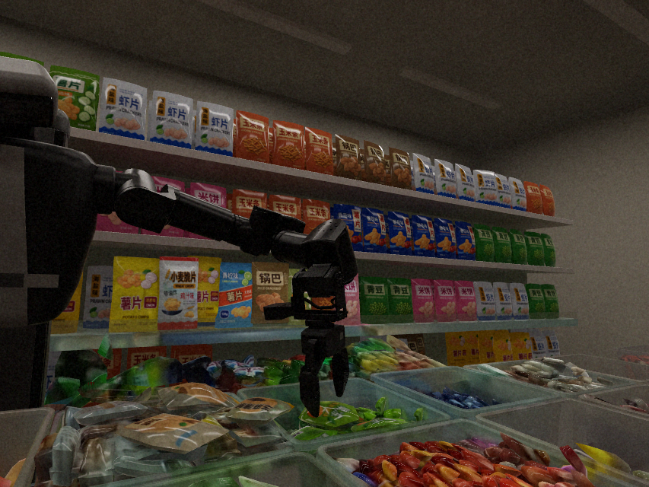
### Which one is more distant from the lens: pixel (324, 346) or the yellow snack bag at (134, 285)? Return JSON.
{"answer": "yellow snack bag at (134, 285)"}

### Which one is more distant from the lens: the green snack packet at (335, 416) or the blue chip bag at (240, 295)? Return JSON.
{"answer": "blue chip bag"}

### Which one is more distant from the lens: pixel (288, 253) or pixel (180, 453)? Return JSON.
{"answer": "pixel (288, 253)"}

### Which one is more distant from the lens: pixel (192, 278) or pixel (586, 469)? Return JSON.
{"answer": "pixel (192, 278)"}

